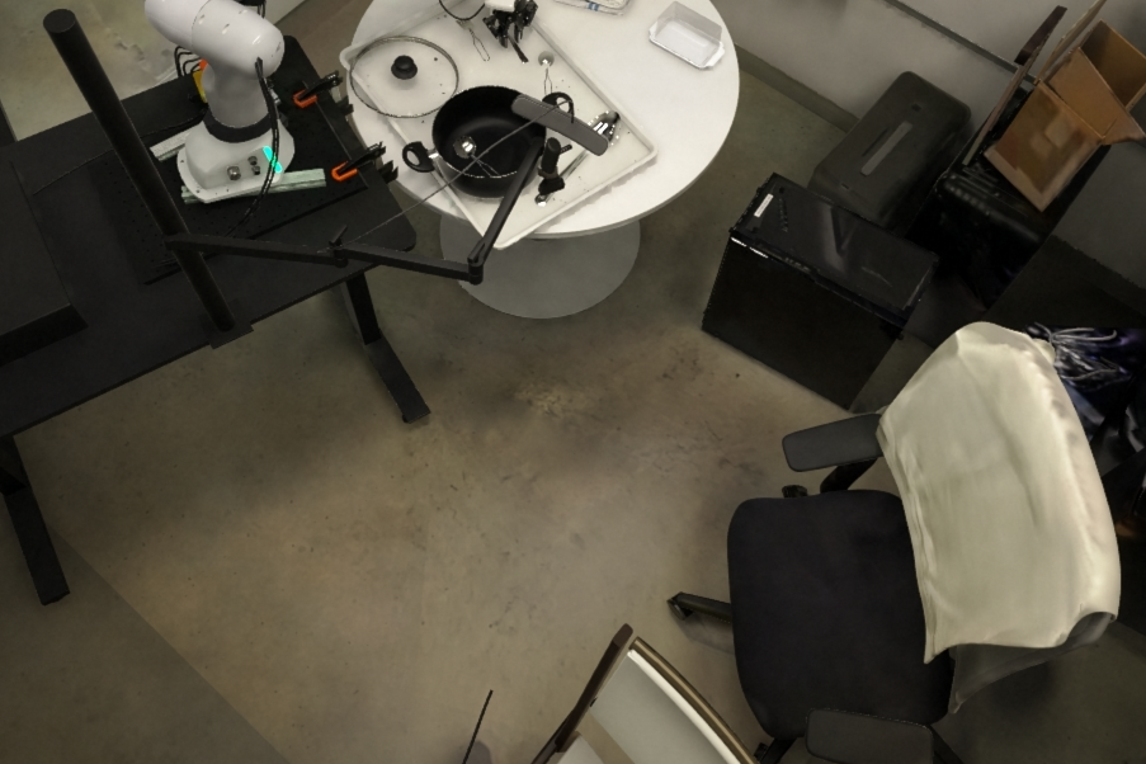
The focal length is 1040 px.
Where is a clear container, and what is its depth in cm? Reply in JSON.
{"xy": [688, 36], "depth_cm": 235.4}
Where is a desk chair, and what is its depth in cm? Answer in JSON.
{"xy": [998, 414], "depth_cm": 178.2}
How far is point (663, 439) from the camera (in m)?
2.749
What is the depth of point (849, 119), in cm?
317.6
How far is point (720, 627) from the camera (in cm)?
252.7
